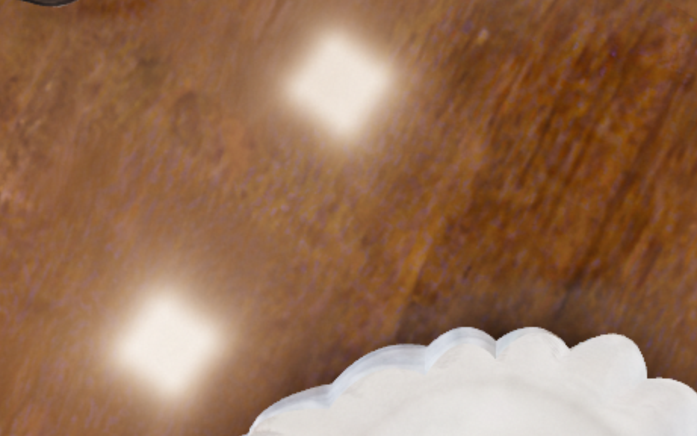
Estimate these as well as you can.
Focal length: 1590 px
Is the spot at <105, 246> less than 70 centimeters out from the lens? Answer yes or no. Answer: yes
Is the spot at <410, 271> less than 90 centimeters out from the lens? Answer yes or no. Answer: yes
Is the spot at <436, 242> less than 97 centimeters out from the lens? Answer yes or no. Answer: yes
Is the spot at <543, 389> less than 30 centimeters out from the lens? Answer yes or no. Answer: no
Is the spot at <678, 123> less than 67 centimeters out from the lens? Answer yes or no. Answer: yes
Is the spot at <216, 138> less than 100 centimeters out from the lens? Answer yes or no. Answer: yes
